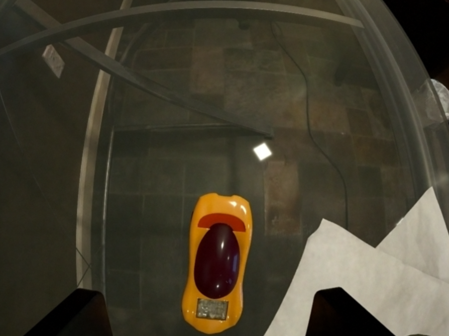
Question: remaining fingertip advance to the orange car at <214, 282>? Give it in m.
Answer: 0.042 m

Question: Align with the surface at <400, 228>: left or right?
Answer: right

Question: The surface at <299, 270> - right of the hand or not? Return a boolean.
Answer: true

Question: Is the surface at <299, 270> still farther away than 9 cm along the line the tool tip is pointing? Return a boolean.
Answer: false

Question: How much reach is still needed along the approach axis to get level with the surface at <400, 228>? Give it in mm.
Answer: 65 mm

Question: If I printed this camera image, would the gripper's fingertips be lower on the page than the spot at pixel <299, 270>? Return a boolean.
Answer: true

